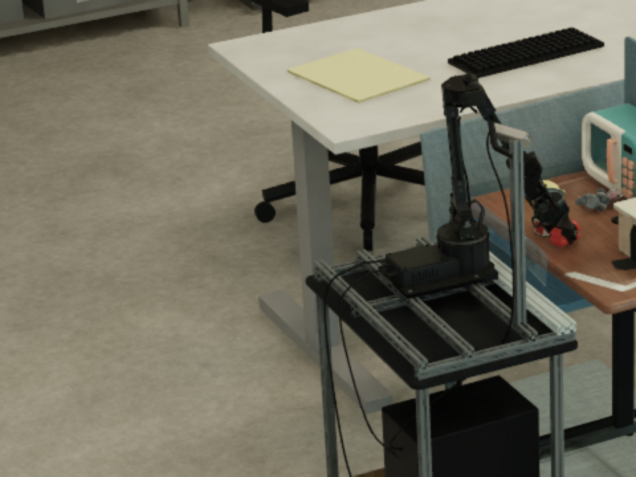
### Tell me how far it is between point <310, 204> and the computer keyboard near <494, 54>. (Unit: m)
0.56

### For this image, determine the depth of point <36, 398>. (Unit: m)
5.40

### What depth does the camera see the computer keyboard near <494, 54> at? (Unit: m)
5.26

